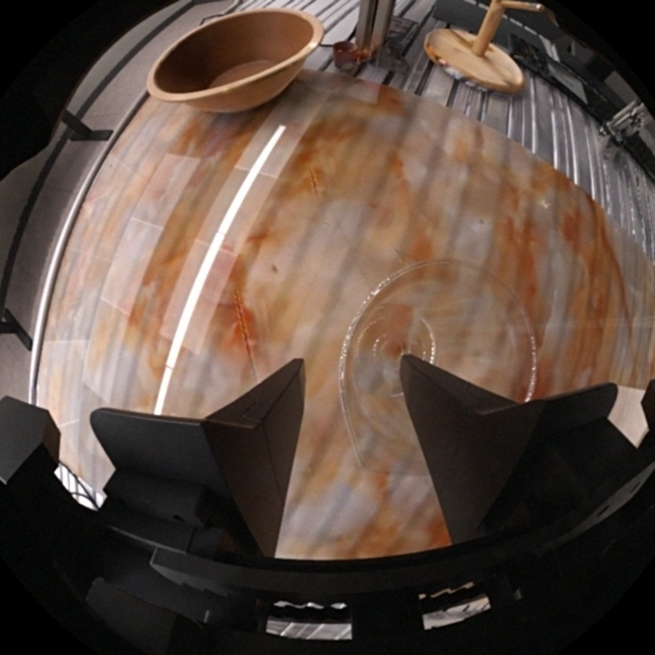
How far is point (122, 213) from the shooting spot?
233mm

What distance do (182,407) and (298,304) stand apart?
14.7 centimetres

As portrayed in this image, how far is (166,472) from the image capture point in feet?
0.131

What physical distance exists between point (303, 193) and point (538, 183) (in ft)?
0.891

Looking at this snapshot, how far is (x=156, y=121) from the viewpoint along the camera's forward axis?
0.235m

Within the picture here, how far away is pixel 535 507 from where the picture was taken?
3.4 centimetres

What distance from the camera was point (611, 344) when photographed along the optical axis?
0.711 ft

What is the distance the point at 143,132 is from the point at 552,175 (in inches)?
20.46

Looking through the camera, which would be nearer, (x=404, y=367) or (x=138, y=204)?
(x=404, y=367)

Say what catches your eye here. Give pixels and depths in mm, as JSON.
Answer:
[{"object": "wooden mug stand", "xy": [453, 49], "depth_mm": 209}, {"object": "small reddish-brown cup", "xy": [344, 52], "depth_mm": 200}, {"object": "brown bowl", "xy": [245, 54], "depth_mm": 218}]

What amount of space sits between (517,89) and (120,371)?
1.980 ft

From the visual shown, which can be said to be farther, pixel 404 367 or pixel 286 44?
pixel 286 44

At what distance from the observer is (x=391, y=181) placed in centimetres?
22.6

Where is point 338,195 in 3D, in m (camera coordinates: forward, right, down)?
(0.227, 0.010, -0.118)

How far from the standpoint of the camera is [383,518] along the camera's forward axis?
22.2 cm

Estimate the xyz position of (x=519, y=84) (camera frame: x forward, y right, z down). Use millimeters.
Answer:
(206, 269, -341)

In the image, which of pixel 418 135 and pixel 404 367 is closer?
pixel 404 367

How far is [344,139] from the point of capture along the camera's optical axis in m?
0.228
